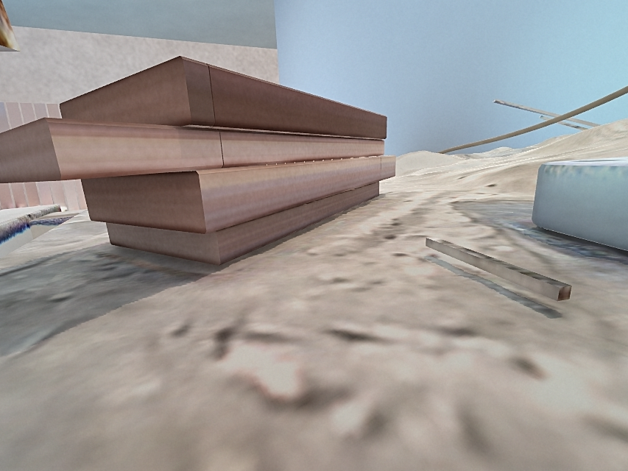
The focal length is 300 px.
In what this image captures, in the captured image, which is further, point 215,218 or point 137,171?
point 215,218

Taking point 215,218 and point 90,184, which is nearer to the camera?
point 215,218

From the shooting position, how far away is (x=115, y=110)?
0.305 feet

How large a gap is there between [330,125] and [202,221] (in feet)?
0.298

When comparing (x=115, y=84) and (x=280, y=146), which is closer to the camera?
(x=115, y=84)

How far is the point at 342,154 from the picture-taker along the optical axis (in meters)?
0.171

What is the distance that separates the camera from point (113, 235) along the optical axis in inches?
5.09

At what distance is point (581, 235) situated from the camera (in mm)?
110

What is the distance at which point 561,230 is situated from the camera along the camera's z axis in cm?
11.8

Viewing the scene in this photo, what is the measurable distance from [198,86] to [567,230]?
134mm

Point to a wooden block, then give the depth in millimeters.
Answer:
(148, 149), 70 millimeters

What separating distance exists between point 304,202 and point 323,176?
2.2 centimetres

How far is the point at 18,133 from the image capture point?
0.060 m

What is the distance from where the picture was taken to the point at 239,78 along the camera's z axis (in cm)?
9.2

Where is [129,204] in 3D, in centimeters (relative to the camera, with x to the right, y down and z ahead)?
(-6.9, -1.2, 10.4)

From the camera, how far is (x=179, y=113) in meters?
0.079

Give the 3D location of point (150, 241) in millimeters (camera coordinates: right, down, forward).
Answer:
(-68, 3, 116)

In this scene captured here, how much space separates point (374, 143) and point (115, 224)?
0.172 metres
